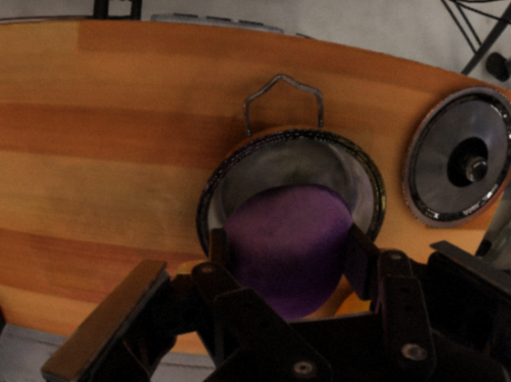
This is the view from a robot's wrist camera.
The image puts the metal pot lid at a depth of 0.183 m.
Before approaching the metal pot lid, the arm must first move 0.133 m right and 0.041 m up.
